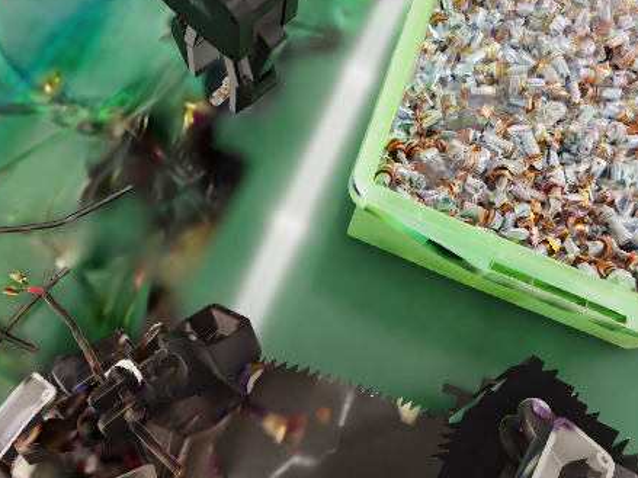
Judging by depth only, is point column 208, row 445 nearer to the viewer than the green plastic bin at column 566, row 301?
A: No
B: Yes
B
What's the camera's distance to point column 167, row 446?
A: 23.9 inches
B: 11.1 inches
B
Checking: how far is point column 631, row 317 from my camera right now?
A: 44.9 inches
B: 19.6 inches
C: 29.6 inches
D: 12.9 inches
D
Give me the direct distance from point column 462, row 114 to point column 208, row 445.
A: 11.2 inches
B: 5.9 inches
A
